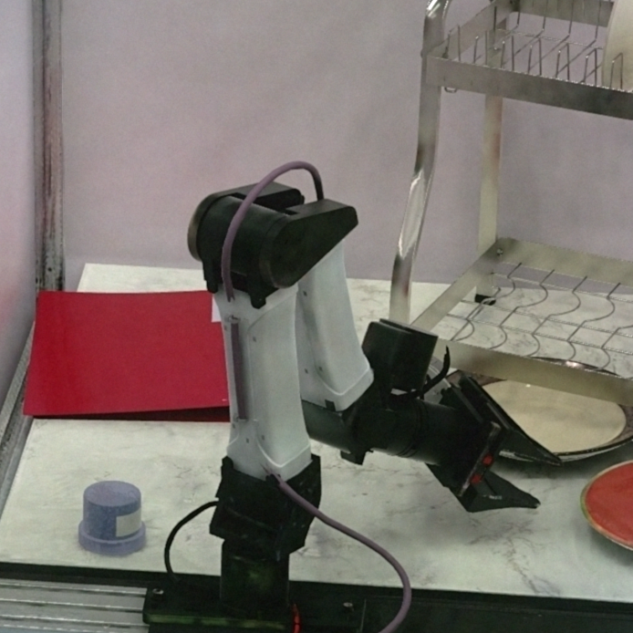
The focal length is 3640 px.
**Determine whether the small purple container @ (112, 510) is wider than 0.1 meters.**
No

